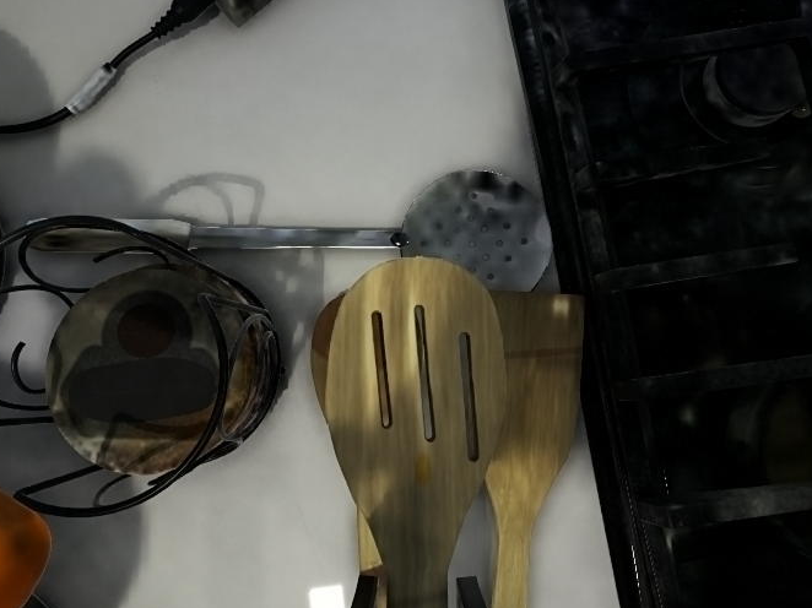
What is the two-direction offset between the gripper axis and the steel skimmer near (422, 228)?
right 4 millimetres, then up 165 millimetres
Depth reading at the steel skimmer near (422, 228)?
248 millimetres
